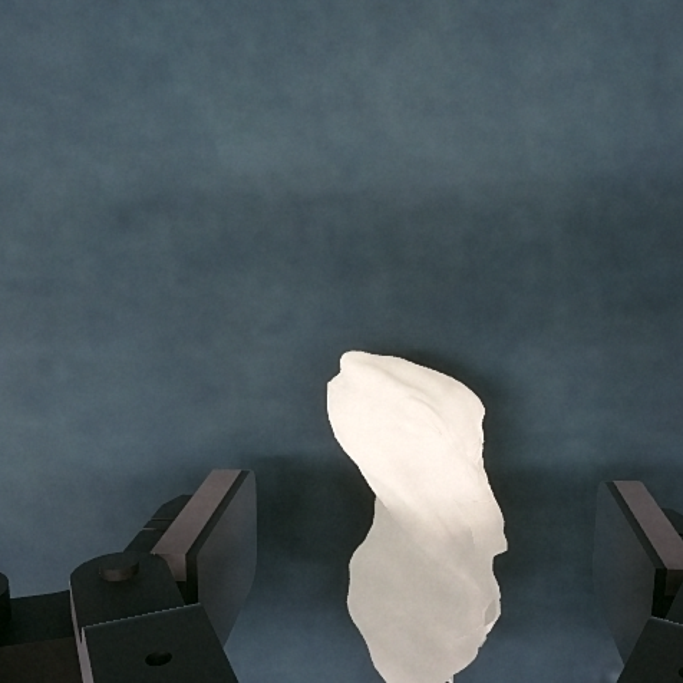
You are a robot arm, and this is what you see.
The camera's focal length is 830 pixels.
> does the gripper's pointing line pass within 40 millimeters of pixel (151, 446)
no
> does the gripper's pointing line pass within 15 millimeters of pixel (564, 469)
no
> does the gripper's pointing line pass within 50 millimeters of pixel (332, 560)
yes
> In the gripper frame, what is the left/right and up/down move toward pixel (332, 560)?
It's 1.9 centimeters to the left and 1.2 centimeters down in the gripper's frame.
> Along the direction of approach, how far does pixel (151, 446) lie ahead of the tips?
Looks like 1.2 centimeters.
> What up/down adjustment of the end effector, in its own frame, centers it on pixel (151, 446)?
The TCP, moving up or down in the end effector's frame to center on pixel (151, 446), needs to go 1.1 centimeters up.
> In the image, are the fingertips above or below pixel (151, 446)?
In the image, the fingertips are below pixel (151, 446).
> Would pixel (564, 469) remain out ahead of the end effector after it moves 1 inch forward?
no
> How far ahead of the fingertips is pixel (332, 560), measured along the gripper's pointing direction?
Estimated 1.2 centimeters.
